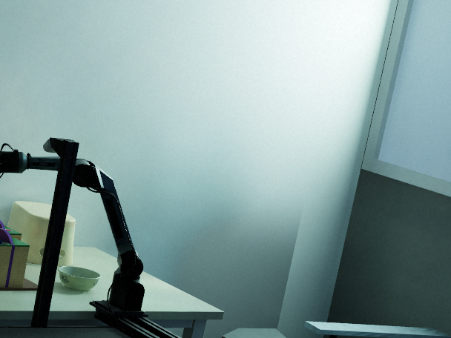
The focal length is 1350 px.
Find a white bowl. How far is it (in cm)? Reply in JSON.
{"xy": [79, 279], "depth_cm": 385.3}
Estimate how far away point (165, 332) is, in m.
3.548
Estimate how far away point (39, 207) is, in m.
4.250
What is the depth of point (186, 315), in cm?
388.1
